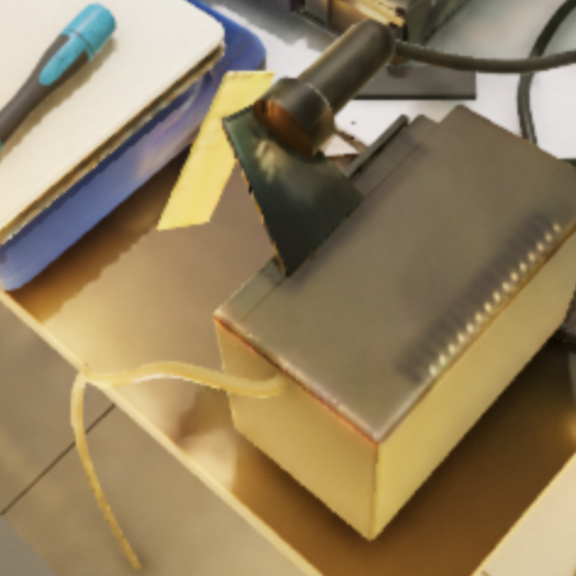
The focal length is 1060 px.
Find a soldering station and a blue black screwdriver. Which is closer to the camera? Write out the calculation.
Soldering station: at (389, 281), depth ~ 34.5 cm
Blue black screwdriver: at (103, 28), depth ~ 47.2 cm
Compare the depths: 34.5 < 47.2
Answer: soldering station
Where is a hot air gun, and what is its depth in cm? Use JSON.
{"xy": [281, 108], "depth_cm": 36.0}
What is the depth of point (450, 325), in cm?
33.3
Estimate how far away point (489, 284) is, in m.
0.339
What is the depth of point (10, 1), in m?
0.512
